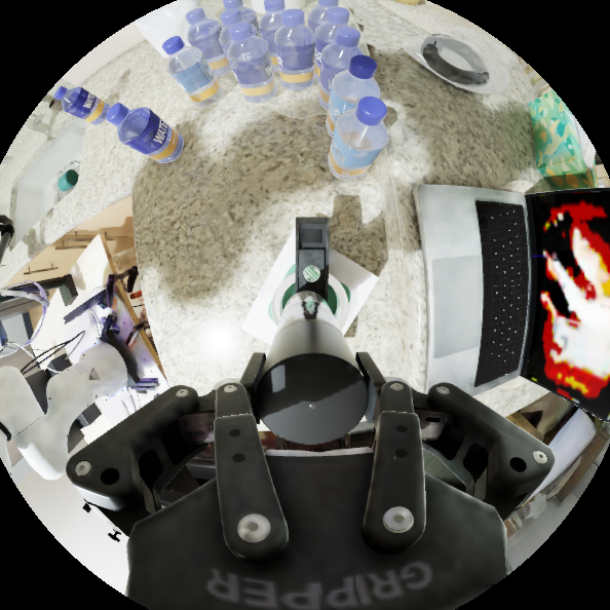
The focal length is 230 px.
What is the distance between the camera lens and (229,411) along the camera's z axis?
65 millimetres

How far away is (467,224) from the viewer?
0.231 m

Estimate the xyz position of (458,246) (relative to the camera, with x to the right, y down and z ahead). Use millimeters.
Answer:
(191, -73, 237)

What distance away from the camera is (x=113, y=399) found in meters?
0.569

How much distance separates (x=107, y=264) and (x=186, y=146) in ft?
1.378

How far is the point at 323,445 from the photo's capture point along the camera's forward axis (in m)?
1.479

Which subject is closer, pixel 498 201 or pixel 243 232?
pixel 498 201

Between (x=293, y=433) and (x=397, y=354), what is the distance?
32.7 cm

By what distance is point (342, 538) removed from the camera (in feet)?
0.089

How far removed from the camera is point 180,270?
0.377 m

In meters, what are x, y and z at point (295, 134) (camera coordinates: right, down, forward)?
(-0.016, -0.298, 0.326)

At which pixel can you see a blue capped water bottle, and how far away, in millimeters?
(365, 144), 212 millimeters

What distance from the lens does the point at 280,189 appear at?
13.73 inches

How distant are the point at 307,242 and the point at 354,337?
0.680 ft

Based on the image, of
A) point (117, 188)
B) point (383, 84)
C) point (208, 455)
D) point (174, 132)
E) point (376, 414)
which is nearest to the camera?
point (376, 414)

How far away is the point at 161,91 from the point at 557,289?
83.8cm

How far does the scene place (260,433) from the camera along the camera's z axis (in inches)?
57.47

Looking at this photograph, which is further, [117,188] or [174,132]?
[117,188]
